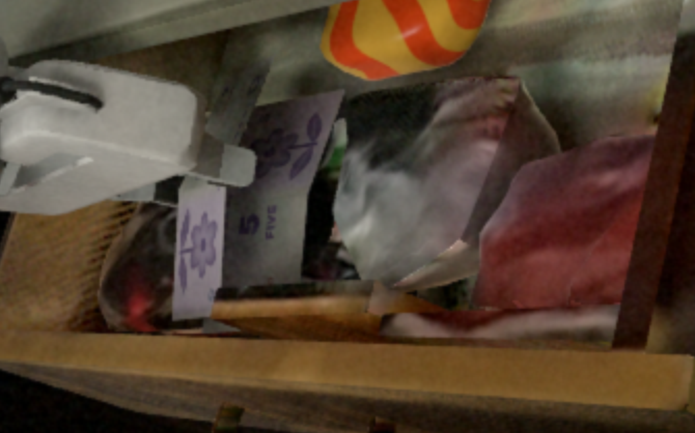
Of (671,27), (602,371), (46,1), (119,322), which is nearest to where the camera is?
(602,371)

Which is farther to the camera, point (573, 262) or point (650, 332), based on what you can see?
point (573, 262)

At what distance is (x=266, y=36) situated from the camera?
2.779 feet

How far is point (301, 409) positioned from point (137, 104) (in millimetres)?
145

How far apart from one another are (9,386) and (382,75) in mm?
426

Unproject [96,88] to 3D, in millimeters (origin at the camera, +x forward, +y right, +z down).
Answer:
(595, -104, -53)

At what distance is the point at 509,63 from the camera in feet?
2.142

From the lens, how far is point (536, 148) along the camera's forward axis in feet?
1.850

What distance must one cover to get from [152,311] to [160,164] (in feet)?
0.562

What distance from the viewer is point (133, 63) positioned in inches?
33.33

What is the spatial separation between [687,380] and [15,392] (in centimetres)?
70.9

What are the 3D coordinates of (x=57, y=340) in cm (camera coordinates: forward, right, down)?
(68.7, -13.9, 6.0)

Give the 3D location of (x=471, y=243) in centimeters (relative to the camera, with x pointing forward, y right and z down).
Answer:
(55.3, 4.8, 1.0)

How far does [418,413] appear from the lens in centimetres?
51.8

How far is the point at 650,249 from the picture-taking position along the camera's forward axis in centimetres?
41.2

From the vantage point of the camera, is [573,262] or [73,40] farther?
[73,40]

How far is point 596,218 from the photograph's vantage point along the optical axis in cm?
48.8

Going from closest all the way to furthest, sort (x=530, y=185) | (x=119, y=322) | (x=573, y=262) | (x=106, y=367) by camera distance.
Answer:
(x=573, y=262), (x=530, y=185), (x=106, y=367), (x=119, y=322)

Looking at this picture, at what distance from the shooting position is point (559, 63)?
0.625 m

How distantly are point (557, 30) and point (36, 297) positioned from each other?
34.1 cm

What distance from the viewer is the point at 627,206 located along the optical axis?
47.6 centimetres

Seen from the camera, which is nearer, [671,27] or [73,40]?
[671,27]

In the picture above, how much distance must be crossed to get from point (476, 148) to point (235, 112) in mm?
203
